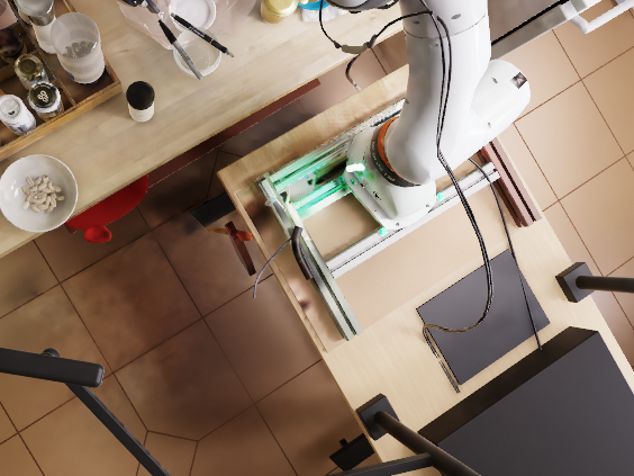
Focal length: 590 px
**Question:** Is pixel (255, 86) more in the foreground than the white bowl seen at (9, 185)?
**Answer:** nope

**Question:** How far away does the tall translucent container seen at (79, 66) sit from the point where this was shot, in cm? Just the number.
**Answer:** 96

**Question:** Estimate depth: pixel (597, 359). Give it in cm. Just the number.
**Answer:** 135

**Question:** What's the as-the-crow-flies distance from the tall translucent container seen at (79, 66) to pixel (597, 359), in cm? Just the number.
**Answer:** 121

